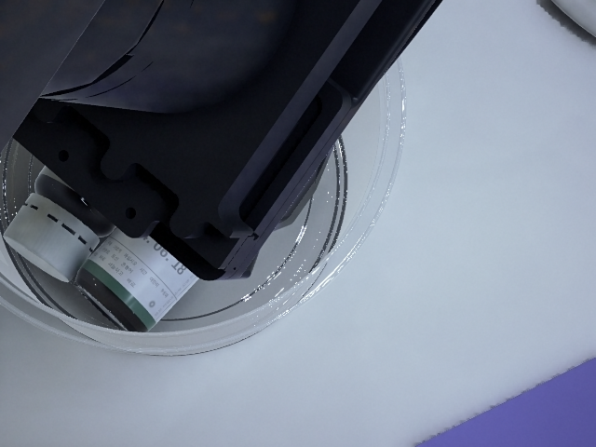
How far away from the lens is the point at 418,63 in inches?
23.24

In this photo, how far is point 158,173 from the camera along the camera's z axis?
0.446m

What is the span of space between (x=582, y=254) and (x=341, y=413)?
0.252 ft

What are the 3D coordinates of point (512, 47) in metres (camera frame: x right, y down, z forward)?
(0.058, -0.048, 0.592)

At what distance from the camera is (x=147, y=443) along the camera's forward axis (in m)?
0.566

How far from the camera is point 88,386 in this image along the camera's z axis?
1.868 ft

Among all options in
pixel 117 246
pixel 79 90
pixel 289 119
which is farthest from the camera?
pixel 117 246

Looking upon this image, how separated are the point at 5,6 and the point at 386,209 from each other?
291mm

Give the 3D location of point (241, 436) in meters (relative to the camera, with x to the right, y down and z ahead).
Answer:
(-0.015, 0.055, 0.567)

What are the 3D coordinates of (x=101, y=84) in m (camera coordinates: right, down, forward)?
(-0.035, -0.025, 0.394)

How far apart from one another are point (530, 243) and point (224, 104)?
161mm

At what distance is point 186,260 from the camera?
1.517 feet

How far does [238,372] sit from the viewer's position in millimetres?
570

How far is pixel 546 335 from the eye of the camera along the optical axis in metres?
0.573

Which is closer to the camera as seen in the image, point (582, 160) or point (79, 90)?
point (79, 90)

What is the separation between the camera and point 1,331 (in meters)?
0.572

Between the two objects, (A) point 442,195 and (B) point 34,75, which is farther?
(A) point 442,195

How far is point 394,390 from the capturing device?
570 millimetres

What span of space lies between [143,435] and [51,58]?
25.7 cm

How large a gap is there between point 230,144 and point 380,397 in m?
0.147

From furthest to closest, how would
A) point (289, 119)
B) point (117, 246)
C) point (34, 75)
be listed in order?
point (117, 246) → point (289, 119) → point (34, 75)

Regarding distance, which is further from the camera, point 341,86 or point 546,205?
point 546,205

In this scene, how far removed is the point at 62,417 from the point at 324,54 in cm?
17.2
